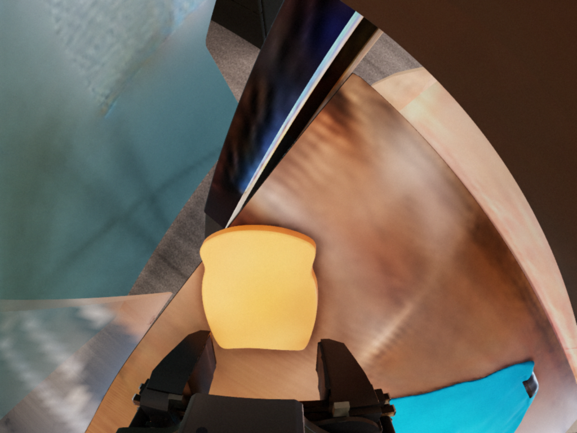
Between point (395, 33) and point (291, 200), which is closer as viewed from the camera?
point (395, 33)

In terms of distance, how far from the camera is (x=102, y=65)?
0.585 ft

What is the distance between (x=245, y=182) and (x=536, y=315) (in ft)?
0.805

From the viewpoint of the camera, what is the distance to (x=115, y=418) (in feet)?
0.470

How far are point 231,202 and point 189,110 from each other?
0.351 meters

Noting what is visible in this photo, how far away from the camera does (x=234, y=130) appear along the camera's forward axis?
0.096m

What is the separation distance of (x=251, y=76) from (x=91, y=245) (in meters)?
0.475

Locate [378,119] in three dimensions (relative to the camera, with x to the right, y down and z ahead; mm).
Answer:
(45, -49, 121)

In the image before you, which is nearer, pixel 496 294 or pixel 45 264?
pixel 496 294

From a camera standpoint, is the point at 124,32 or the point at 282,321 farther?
the point at 124,32

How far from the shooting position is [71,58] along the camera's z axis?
0.139 meters

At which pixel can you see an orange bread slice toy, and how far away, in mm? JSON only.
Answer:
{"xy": [258, 309], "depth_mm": 119}

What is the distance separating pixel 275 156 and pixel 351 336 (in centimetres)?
13.4

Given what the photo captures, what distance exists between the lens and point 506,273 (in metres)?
0.132

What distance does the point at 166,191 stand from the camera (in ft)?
1.904

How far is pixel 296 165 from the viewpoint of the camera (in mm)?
123

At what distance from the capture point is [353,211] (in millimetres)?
126

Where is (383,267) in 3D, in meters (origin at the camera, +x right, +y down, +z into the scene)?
(0.049, 0.026, 0.129)
